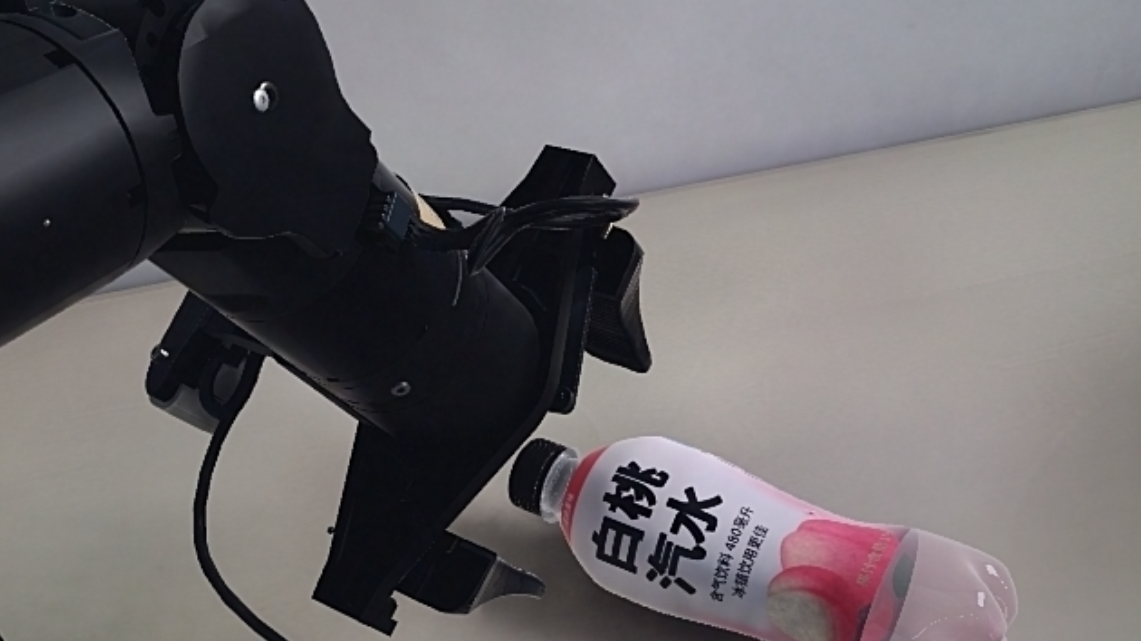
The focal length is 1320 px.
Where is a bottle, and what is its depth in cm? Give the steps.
Location: (781, 571)
Edge pixels: (747, 635), (796, 498)
Apparent size = √((796 - 747)² + (635 - 498)²) = 145 px
Real size ≈ 5.6 cm
Depth = focal length × real size / apparent size = 1320 × 5.6 / 145 = 51.0 cm
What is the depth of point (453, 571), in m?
0.409
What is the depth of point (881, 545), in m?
0.482
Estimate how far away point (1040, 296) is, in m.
0.695
